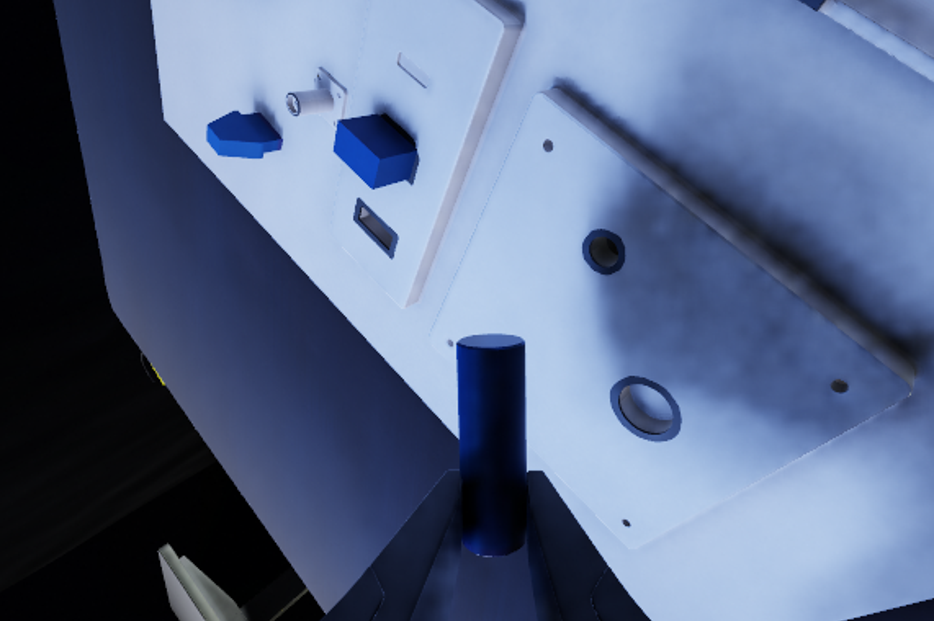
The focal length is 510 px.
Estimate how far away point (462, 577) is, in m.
0.309
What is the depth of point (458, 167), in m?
0.160
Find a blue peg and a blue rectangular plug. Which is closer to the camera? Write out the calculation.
Blue peg: at (488, 466), depth: about 11.2 cm
Blue rectangular plug: at (393, 159), depth: about 15.9 cm
Comparison: 11.2 < 15.9
Closer to the camera: blue peg
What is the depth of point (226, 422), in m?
0.508
